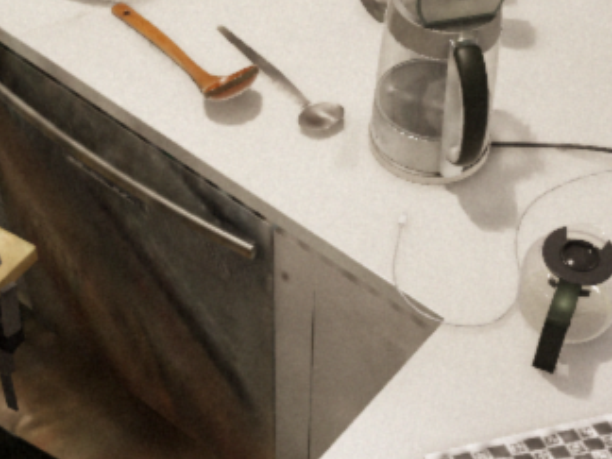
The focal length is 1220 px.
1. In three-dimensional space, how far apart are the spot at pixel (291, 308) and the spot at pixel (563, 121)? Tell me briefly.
About 0.44 meters apart.
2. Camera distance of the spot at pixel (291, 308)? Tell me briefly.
Close to 1.66 meters.
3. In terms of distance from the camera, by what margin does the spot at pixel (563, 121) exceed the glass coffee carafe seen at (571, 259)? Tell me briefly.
About 0.27 meters further away.
